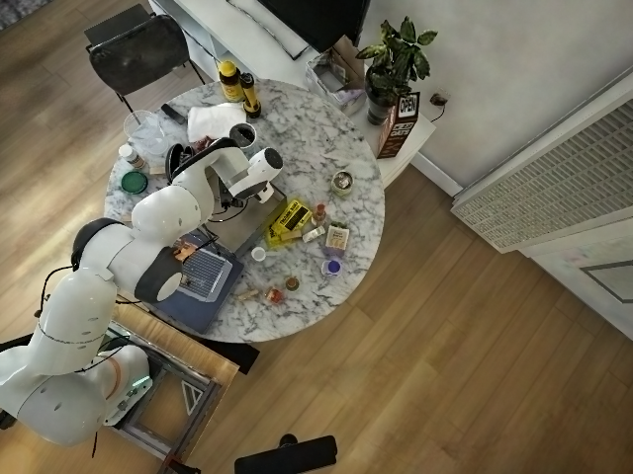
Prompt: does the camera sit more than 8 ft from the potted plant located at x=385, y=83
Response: nope

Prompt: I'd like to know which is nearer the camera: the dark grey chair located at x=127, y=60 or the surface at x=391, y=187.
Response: the dark grey chair located at x=127, y=60

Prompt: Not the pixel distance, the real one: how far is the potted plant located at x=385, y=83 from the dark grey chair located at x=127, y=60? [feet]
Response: 3.7 ft

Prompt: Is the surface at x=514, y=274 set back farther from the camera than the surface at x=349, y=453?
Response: yep

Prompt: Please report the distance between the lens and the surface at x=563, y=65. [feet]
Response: 3.7 ft

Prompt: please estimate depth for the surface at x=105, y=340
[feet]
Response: 3.5 ft

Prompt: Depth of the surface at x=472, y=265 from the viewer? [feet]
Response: 6.6 ft

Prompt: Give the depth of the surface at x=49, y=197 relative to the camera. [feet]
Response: 6.4 ft

